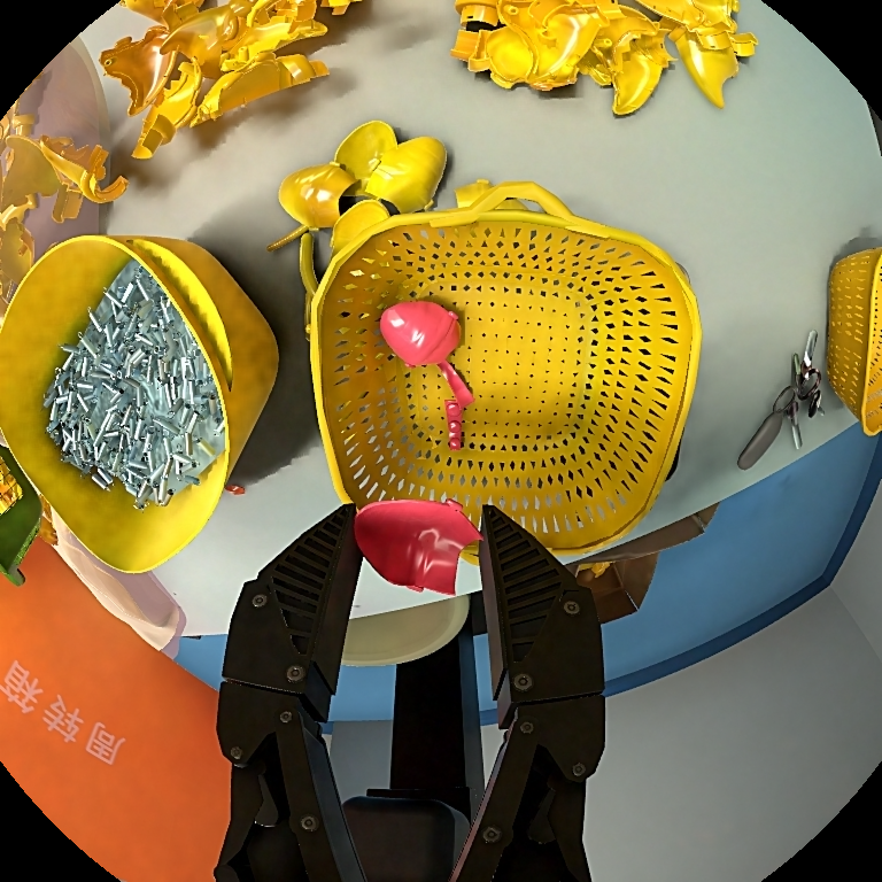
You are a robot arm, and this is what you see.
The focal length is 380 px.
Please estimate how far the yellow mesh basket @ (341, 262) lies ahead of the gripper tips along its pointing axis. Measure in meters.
0.040 m
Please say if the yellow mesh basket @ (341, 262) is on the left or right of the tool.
left
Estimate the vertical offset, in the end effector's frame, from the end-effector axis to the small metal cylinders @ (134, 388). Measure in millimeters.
up 39 mm
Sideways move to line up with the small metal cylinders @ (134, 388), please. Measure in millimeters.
left 191 mm
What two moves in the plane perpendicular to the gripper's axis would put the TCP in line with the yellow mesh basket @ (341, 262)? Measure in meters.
left 0.030 m, then up 0.096 m
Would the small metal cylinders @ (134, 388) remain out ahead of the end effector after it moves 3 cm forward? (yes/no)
yes
